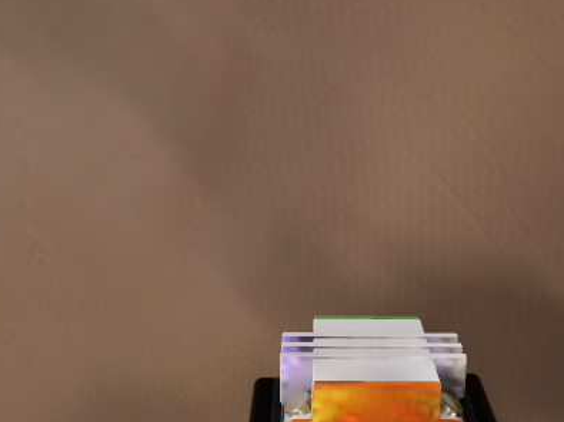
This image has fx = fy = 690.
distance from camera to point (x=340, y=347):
141 mm
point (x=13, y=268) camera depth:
213 mm
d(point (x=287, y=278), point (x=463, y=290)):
53 mm
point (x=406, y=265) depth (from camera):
205 mm
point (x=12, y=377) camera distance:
223 mm
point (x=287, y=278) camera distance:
208 mm
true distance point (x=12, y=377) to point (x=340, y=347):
129 mm
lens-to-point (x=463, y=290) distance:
207 mm
